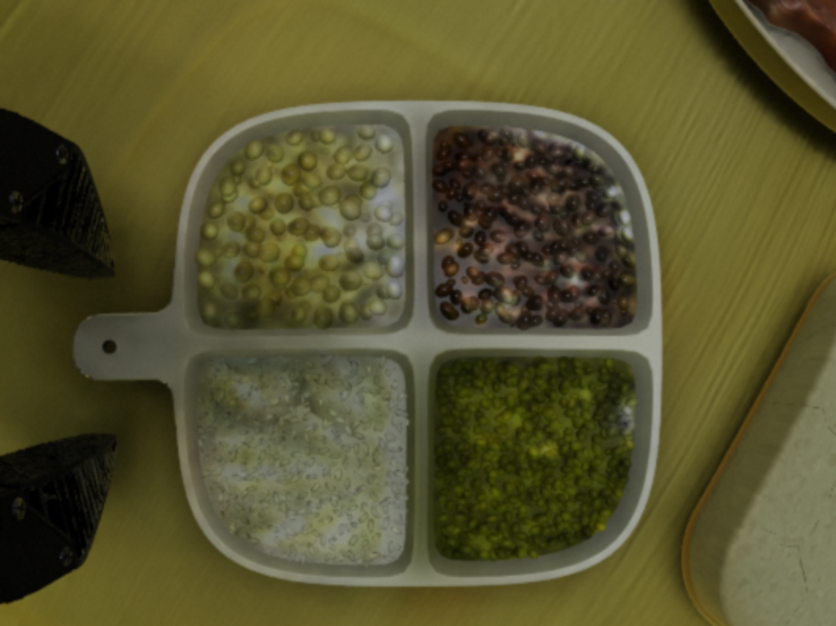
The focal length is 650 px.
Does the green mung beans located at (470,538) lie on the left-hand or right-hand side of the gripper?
right

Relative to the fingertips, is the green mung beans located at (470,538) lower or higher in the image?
lower

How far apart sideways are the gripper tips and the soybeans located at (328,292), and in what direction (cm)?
6.9cm right

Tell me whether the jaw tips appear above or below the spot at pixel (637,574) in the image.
above

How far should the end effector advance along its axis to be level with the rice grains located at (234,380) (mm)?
22mm

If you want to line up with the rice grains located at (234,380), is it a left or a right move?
right

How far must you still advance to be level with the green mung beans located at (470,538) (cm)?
2.3cm

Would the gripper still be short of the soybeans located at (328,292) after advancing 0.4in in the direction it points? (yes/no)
yes

